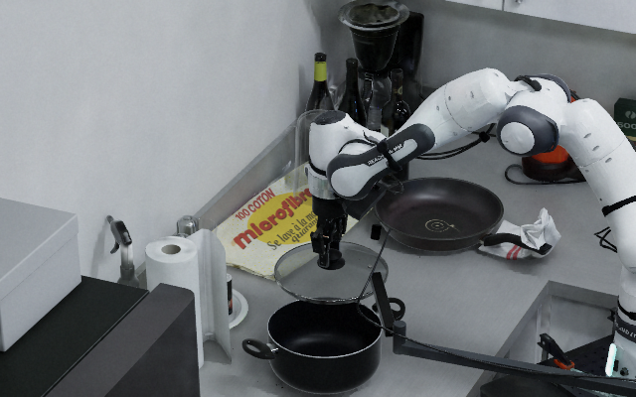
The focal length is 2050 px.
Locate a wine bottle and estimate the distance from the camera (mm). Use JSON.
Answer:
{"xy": [318, 97], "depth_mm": 5158}

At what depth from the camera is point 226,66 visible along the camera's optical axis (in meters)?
4.804

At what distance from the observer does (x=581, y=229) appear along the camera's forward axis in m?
4.949

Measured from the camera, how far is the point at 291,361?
14.050 ft

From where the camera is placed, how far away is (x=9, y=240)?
3085mm

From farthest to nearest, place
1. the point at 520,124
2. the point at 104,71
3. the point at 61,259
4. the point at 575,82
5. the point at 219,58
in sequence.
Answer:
the point at 575,82 > the point at 219,58 > the point at 104,71 > the point at 520,124 > the point at 61,259

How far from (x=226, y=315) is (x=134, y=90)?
52.0cm

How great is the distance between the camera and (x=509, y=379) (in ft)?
13.990

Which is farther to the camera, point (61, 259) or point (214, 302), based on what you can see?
point (214, 302)

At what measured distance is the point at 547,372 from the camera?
3.691 meters

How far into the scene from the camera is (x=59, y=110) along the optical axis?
13.534 feet

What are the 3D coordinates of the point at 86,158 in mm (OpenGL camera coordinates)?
(-481, 84, -4273)

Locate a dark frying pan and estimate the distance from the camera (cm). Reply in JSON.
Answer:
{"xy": [455, 209], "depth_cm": 501.7}

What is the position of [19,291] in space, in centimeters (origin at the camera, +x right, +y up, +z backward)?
(-44.2, -13.8, -304.1)

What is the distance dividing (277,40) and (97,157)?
2.854ft

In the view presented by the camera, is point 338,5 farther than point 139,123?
Yes

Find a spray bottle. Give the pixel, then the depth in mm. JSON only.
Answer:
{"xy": [122, 232], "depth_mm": 4328}

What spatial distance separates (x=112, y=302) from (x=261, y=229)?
178.9 cm

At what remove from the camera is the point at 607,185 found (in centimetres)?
398.9

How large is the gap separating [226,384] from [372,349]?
0.323 m
